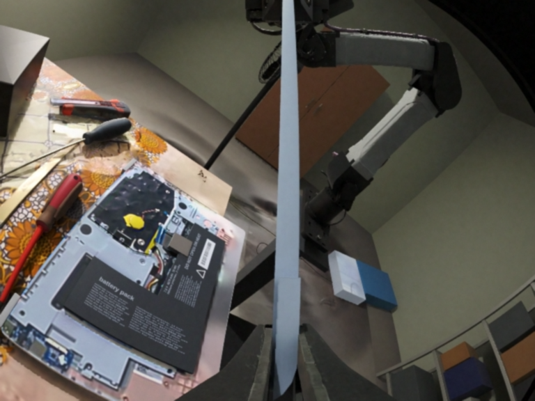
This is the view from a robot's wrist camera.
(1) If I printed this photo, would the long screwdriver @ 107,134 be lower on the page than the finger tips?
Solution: No.
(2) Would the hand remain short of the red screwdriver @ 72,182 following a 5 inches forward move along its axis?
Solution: Yes.
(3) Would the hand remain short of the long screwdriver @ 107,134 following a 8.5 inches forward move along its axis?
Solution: Yes.
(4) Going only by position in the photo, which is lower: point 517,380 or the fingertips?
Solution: Point 517,380.
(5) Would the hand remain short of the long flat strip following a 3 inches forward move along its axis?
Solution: Yes.
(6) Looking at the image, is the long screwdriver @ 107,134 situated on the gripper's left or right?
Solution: left
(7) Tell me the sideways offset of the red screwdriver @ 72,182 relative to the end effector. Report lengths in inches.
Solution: left: 9.7
